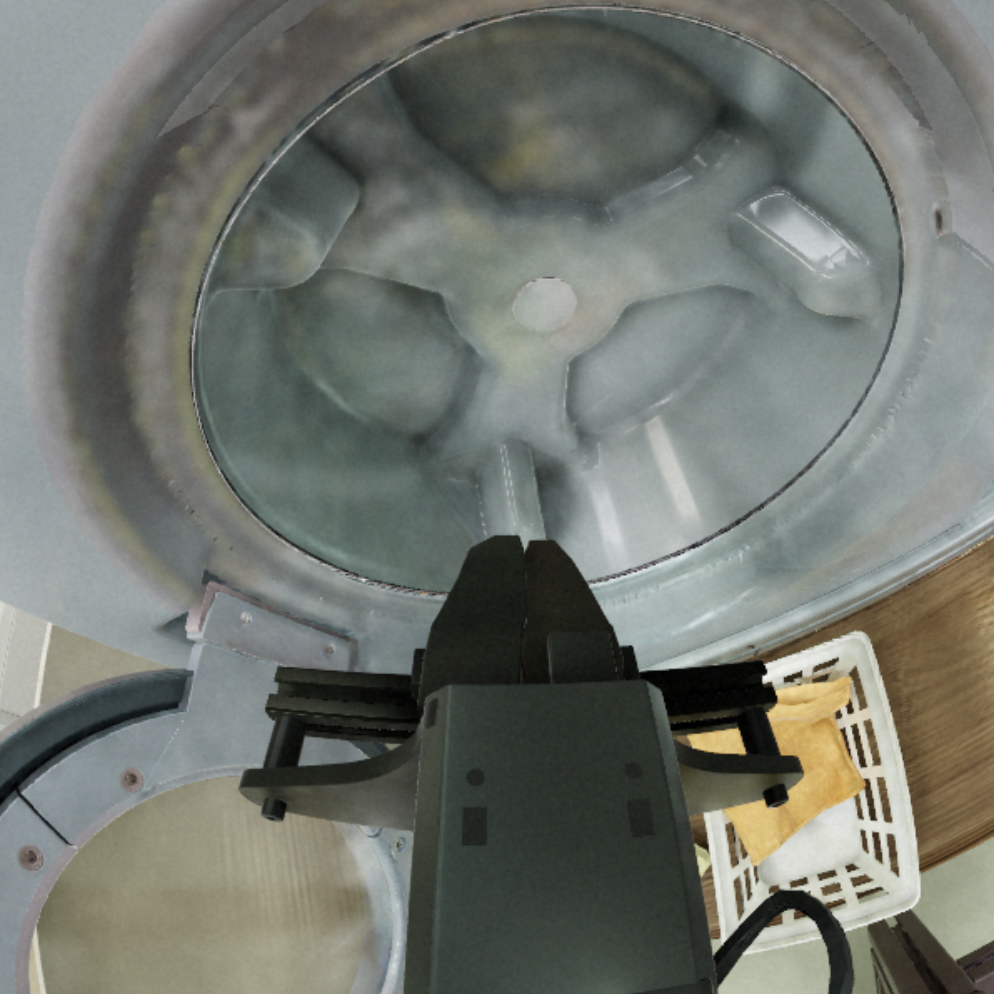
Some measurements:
Along where the gripper points, the separation between its tips and the surface at x=599, y=274 is eleven centimetres.
With respect to the gripper tips, the lateral displacement of the surface at x=804, y=567 is fourteen centimetres right.
The along-axis distance from the fingertips to the surface at x=804, y=567 works out to five centimetres.
